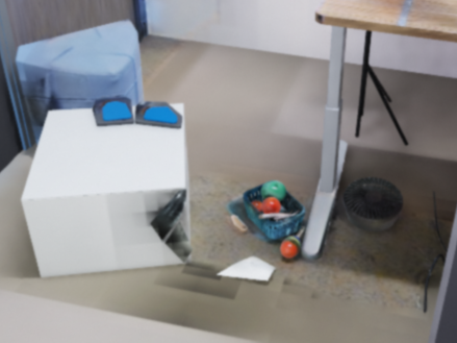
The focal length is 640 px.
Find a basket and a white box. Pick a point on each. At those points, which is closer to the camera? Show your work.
Basket: at (289, 219), depth ≈ 211.2 cm
White box: at (79, 224), depth ≈ 187.7 cm
Depths: 187.7 < 211.2
Closer to the camera: white box
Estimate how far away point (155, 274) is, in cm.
199.1
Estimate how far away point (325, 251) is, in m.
2.111
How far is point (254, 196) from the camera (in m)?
2.243
